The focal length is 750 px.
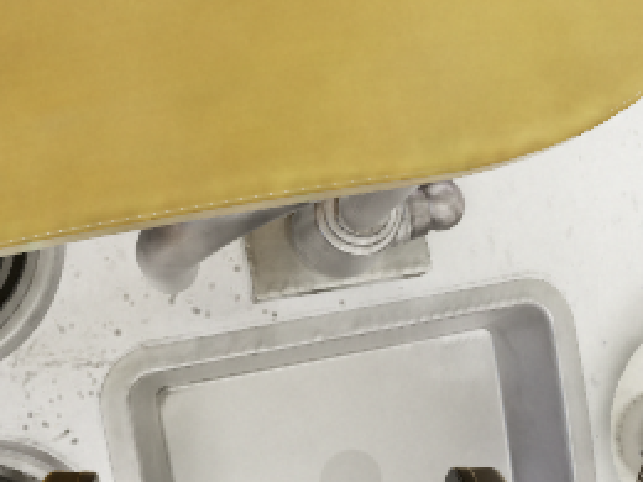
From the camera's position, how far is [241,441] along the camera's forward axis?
423mm

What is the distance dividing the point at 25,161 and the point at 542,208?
0.331 metres

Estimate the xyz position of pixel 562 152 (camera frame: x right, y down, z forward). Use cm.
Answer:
(13.7, -5.2, 41.3)

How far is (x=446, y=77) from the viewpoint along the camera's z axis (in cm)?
13.9

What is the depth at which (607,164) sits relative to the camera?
0.418 meters

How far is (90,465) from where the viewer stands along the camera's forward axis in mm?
344

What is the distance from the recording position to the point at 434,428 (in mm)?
442

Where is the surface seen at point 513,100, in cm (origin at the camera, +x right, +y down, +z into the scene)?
(3.7, -2.7, 14.0)

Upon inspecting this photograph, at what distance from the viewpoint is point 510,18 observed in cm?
14.3

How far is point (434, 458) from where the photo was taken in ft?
1.443

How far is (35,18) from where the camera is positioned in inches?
5.04

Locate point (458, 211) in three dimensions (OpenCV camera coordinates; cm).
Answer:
(6.3, -1.4, 34.3)

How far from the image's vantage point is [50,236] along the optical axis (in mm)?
122
